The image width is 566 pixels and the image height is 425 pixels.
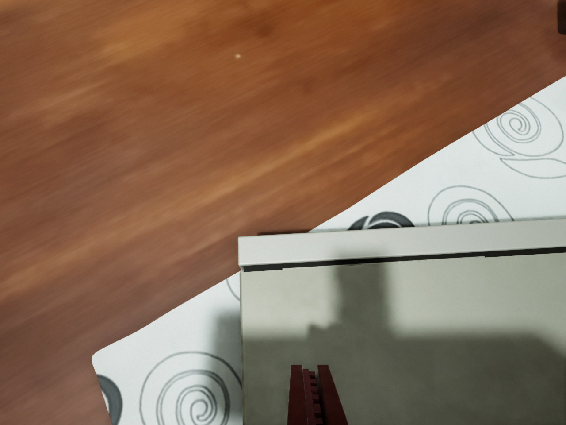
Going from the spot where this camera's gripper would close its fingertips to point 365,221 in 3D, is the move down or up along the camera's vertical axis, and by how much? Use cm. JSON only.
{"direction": "up", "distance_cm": 5.7}

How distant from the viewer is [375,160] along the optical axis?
248 millimetres

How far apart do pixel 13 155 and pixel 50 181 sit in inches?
1.45

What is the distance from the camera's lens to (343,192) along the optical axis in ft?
0.785

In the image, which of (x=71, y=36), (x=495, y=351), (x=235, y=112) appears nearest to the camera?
(x=495, y=351)

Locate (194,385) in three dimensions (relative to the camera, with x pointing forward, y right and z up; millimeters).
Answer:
(196, -50, -98)

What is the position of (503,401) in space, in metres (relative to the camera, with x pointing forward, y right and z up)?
(0.157, 0.100, -0.086)

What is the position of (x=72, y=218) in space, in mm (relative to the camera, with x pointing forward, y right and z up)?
(231, -140, -4)

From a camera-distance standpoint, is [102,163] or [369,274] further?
[102,163]

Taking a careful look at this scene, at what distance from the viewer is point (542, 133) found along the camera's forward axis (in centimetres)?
25.4

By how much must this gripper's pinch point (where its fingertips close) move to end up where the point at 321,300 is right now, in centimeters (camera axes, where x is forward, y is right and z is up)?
(5.3, 1.0, 2.0)

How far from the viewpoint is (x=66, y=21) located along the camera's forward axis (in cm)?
28.8

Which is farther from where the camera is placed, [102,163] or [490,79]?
[490,79]

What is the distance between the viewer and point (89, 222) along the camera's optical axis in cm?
23.0

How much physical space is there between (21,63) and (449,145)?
1.098 ft

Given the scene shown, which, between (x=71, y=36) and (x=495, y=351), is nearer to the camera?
(x=495, y=351)

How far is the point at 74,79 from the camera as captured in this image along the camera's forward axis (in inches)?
10.56

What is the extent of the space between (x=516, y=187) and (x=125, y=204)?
0.268 metres

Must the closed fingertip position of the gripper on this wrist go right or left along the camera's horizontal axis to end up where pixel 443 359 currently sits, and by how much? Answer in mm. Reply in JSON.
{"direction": "right", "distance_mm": 66}

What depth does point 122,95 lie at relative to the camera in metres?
0.264

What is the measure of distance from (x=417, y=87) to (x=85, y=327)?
28.5 cm

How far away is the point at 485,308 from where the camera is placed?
17.1 centimetres

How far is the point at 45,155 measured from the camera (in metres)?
0.246

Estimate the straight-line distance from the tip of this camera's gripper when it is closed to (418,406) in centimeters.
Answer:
6.9

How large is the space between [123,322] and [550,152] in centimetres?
31.1

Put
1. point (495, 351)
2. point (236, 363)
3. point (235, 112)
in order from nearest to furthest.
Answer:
point (495, 351) → point (236, 363) → point (235, 112)

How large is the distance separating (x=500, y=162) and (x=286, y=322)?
0.631 ft
